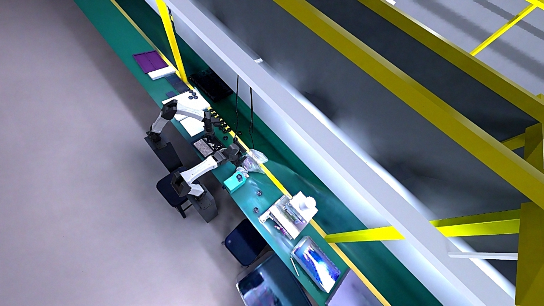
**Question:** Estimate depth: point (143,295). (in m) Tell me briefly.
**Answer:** I'd estimate 1.51 m.

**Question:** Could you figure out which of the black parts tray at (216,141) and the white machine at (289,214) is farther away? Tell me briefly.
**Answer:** Farther: the black parts tray

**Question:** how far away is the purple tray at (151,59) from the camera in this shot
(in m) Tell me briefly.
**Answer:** The depth is 1.81 m.

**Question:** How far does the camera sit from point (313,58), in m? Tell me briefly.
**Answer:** Depth: 0.66 m.

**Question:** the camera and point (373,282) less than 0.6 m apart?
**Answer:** No

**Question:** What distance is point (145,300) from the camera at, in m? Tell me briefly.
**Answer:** I'd say 1.50 m.

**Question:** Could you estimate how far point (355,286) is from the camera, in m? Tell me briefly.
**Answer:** About 1.19 m.

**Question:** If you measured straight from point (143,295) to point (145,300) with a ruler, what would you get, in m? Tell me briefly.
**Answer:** That's roughly 0.05 m.

